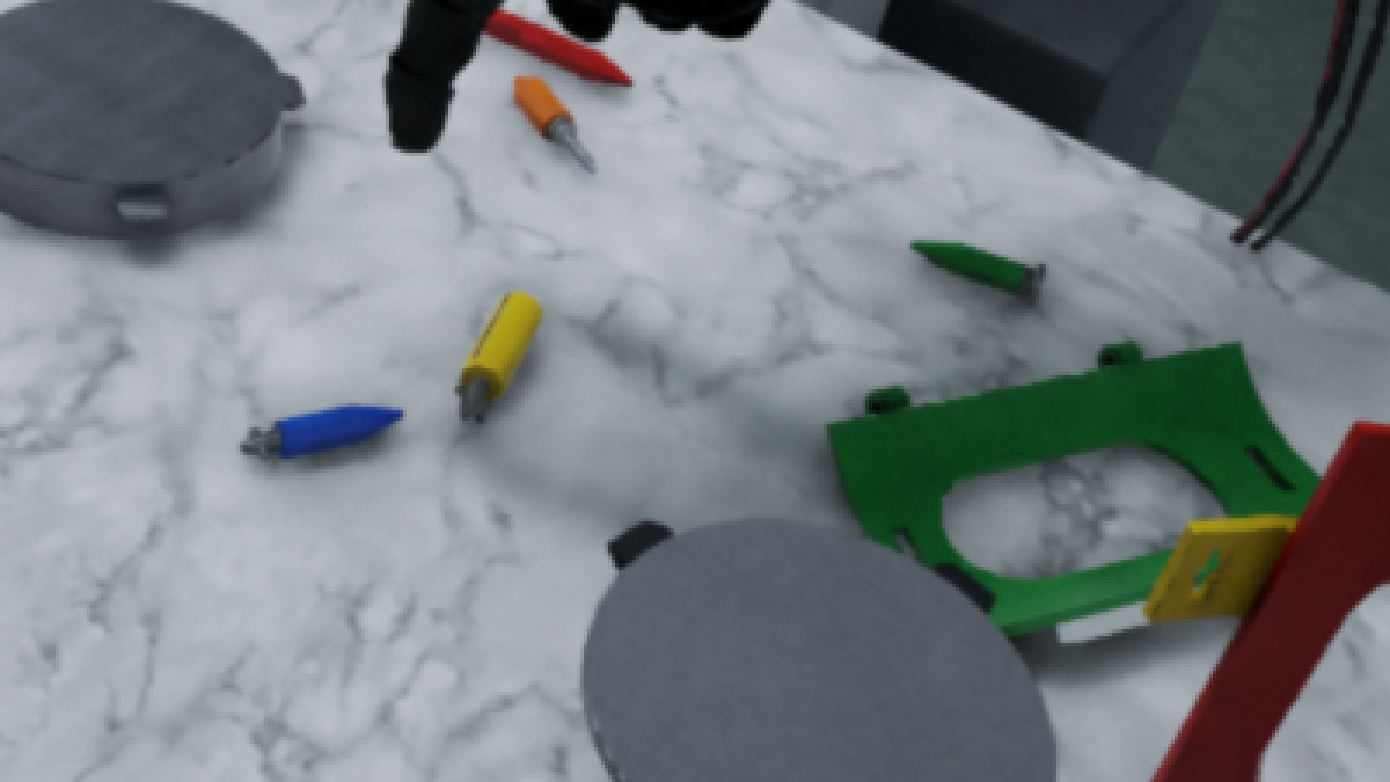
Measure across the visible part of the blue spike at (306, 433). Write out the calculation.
Physical size ~ 5.7 cm
Edge pixels: (240, 447), (402, 415)
Size in the image = sqrt((402 - 240)**2 + (447 - 415)**2) = 165 px
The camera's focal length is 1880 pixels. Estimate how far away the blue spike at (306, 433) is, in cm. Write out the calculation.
Depth = focal length * physical size / size in the image = 1880 * 5.7 / 165 = 64.9 cm
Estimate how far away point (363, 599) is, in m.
0.582
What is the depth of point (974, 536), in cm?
64.6
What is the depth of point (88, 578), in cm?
57.2
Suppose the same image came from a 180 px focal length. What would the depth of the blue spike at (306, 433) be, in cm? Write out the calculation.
Depth = focal length * physical size / size in the image = 180 * 5.7 / 165 = 6.2 cm
